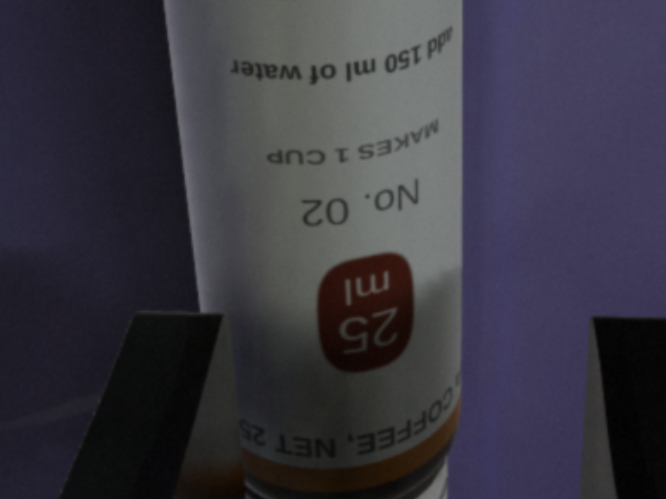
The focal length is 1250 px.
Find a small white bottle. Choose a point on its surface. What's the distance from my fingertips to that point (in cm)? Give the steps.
Where the fingertips would meet: at (411, 404), depth ~ 10.5 cm
Small white bottle: at (273, 123), depth ~ 9.5 cm
Ahead = object depth - fingertip depth = 9.5 - 10.5 = -1.0 cm
Right of the fingertips ~ -1.0 cm
Down from the fingertips ~ -2.3 cm
Distance = sqrt(ahead**2 + right**2 + down**2) = sqrt((-1.0)**2 + (-1.0)**2 + (-2.3)**2) = 2.7 cm
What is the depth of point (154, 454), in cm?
8.3
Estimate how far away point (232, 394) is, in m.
0.10
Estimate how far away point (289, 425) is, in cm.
10.9
